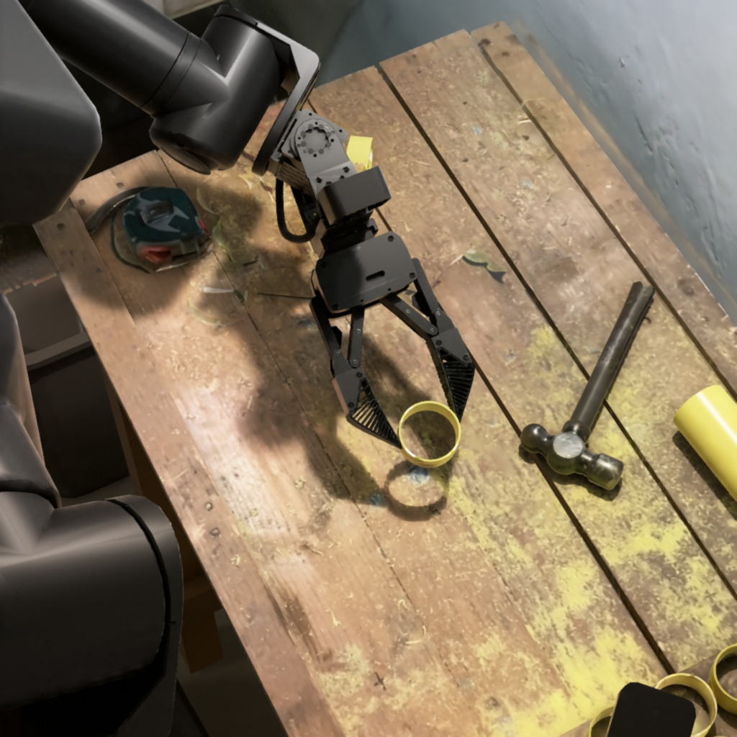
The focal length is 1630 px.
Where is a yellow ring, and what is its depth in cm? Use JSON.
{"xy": [419, 461], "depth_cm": 133.7}
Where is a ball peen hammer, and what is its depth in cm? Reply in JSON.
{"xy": [562, 460], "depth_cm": 137.6}
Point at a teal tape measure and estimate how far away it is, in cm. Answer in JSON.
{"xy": [147, 224], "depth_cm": 150.1}
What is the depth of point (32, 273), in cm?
260.6
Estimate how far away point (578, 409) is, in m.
1.407
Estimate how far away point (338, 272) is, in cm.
133.2
